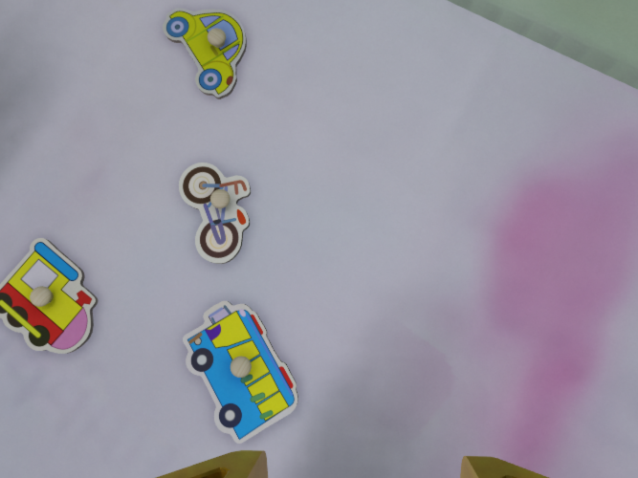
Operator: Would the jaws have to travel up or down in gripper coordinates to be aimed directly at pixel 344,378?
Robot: Down.
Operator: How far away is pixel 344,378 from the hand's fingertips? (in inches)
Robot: 9.4 inches.
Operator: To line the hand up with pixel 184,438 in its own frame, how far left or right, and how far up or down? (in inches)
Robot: 4.2 inches left, 6.4 inches down.
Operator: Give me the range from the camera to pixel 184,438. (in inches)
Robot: 12.5 inches.
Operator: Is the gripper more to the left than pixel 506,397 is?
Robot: Yes.
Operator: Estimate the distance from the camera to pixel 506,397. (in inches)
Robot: 12.6 inches.
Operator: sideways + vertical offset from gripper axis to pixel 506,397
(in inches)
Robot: 3.6 inches right, 5.5 inches down.
